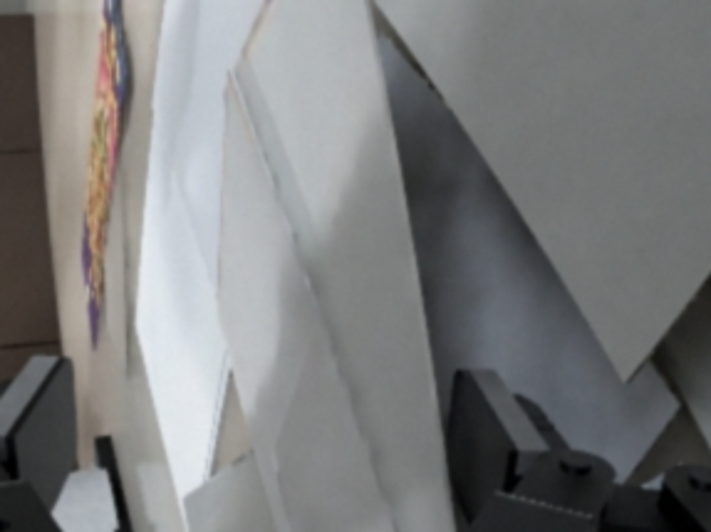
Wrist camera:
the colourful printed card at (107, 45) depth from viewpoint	63.2 centimeters
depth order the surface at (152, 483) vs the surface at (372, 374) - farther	the surface at (152, 483)
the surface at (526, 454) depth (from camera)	11.8 centimeters
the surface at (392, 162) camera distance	13.8 centimeters
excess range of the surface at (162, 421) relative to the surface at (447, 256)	34.2 centimeters
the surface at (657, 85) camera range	8.0 centimeters
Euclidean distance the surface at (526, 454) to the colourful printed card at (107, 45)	59.9 centimeters
